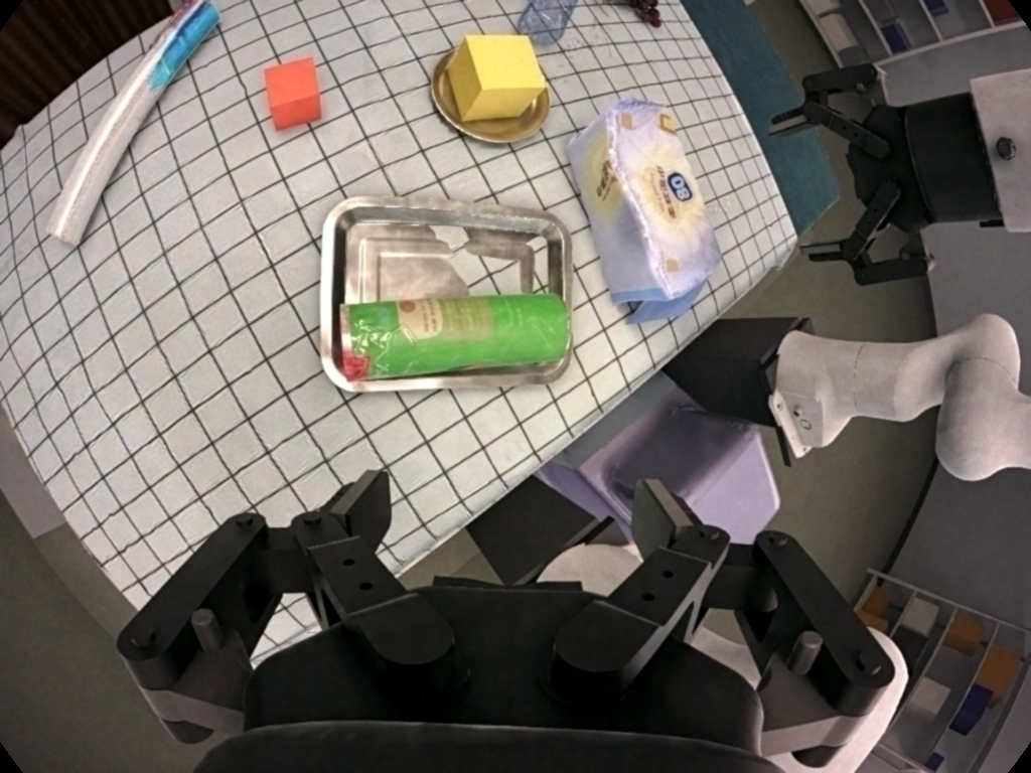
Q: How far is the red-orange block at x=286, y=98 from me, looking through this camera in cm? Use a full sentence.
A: The red-orange block at x=286, y=98 sits 29.0 cm from the camera.
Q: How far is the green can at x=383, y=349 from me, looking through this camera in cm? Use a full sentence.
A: The green can at x=383, y=349 sits 33.4 cm from the camera.
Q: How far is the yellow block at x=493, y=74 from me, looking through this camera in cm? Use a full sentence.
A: The yellow block at x=493, y=74 sits 33.6 cm from the camera.
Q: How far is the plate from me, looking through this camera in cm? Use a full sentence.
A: The plate sits 41.0 cm from the camera.
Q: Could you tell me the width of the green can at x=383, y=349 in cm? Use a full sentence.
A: The real-world width of the green can at x=383, y=349 is close to 6.4 cm.
